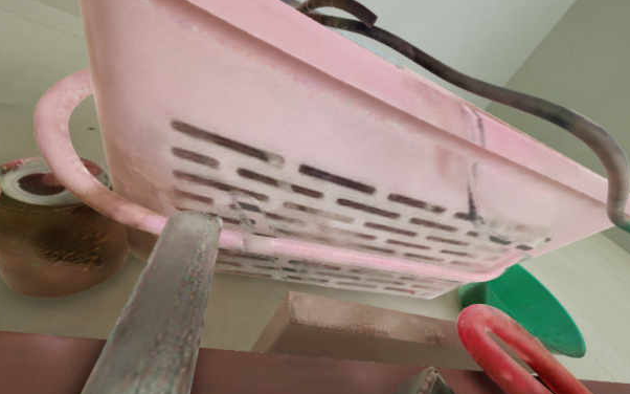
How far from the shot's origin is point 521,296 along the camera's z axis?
377 mm

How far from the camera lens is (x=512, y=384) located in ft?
0.277

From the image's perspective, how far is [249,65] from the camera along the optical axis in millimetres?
98

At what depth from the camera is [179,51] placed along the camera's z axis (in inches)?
3.74

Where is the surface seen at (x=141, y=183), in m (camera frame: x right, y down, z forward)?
(-0.107, -0.008, 0.151)

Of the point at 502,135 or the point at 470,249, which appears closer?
the point at 502,135

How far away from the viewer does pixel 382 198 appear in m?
0.164

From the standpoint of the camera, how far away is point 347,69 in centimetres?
9.2

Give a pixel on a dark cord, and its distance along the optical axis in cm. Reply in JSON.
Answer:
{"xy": [590, 138], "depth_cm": 7.0}

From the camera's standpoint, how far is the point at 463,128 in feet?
0.368

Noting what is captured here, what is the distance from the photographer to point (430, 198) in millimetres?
166

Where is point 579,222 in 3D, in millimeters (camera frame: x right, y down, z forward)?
(231, 22, 196)

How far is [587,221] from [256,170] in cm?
27.9

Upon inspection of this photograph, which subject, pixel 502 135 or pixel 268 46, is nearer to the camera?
pixel 268 46

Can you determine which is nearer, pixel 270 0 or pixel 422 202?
pixel 270 0

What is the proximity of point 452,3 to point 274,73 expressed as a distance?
205.9 centimetres

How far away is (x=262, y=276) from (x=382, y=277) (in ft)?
0.439

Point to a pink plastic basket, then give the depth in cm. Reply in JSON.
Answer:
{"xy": [394, 150], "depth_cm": 13.1}

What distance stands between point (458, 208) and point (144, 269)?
19.1 centimetres
